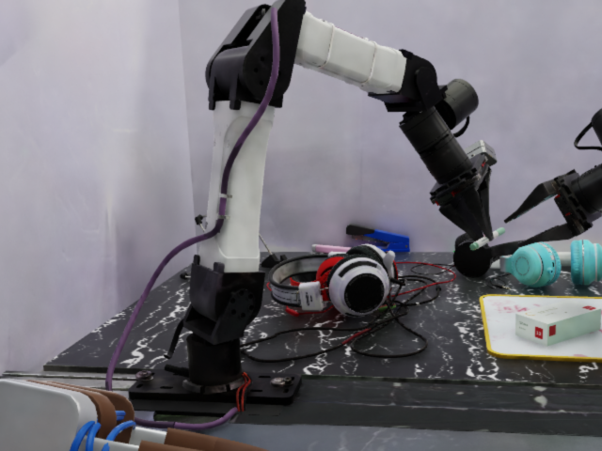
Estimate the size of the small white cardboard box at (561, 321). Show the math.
True size ~ 12.8 cm
Edges: (515, 334), (600, 311)
Size in pixels = sqrt((600 - 515)**2 + (334 - 311)**2) = 88 px
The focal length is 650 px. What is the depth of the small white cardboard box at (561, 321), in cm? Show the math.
Depth = focal length * true size / size in pixels = 650 * 12.8 / 88 = 94.5 cm
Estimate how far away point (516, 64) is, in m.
1.40
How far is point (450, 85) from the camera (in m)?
0.95
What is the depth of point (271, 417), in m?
0.71
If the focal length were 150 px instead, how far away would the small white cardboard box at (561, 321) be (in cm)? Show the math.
Depth = focal length * true size / size in pixels = 150 * 12.8 / 88 = 21.8 cm
